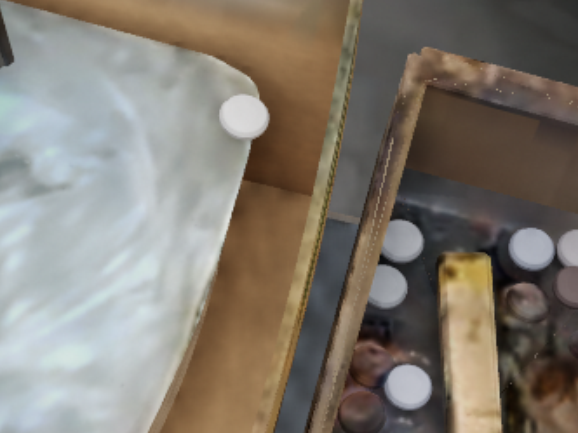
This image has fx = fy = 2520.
Give me the range from the camera to the light yellow stick @ (470,426). Give it in inches. Format: JSON

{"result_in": 33.9}

If you measured from the camera, how much farther would point (552,0) be than point (350,320) in inches? Format: JSON

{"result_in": 43.8}

Measure the straight-line distance from point (552,0) to the light yellow stick @ (470,426). Give it in inches. Format: JSON

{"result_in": 43.7}

What depth would a depth sensor at the camera report for point (507,404) in inches? Format: JSON

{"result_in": 34.6}

